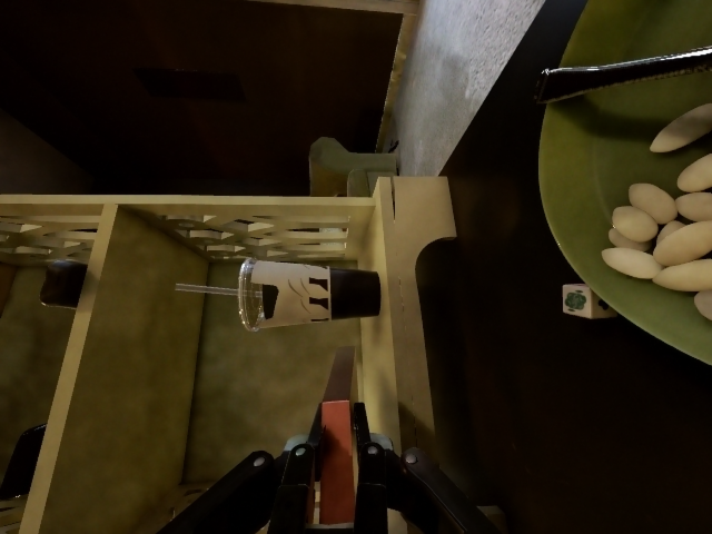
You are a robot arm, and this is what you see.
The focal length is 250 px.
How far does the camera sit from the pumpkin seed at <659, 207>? 107 mm
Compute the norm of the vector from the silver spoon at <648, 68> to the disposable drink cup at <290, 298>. 280 mm
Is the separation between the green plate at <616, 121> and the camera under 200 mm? yes
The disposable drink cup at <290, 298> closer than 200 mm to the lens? no
